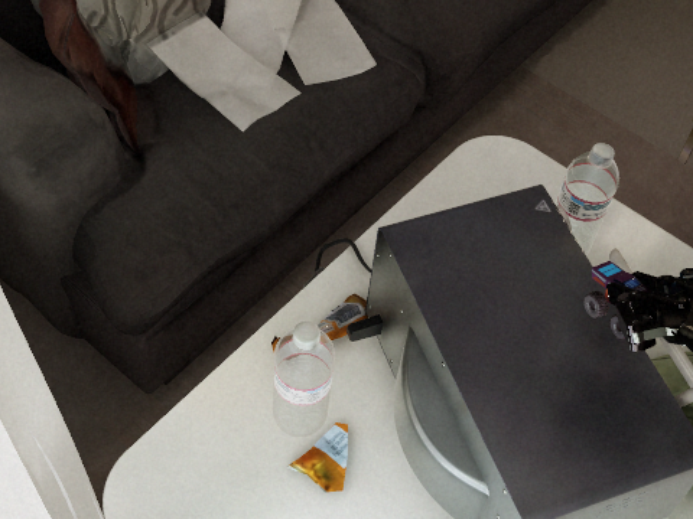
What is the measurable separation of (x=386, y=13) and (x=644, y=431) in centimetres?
130.8

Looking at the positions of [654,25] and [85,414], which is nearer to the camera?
[85,414]

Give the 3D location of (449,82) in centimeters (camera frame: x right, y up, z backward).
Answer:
(21.2, 36.3, -200.2)

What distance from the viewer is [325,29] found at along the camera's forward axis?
1.974 m

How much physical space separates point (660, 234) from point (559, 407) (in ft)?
1.596

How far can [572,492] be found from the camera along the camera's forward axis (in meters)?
0.899

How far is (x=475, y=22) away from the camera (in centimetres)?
205.3

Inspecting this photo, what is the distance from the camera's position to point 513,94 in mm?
2533

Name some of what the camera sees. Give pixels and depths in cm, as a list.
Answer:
- snack wrapper [332, 467]: 109.7 cm
- water bottle [308, 410]: 106.4 cm

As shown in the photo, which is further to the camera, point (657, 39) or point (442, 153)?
point (657, 39)

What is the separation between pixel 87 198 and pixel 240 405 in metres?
0.652

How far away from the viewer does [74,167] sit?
1.565 metres

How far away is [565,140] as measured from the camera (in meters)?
2.451

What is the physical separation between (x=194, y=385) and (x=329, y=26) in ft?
2.566

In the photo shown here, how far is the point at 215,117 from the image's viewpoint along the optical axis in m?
1.825

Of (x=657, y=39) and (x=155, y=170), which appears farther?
(x=657, y=39)

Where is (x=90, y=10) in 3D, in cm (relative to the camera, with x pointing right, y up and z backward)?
(-45.5, 44.2, -172.6)

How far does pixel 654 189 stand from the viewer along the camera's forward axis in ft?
7.799
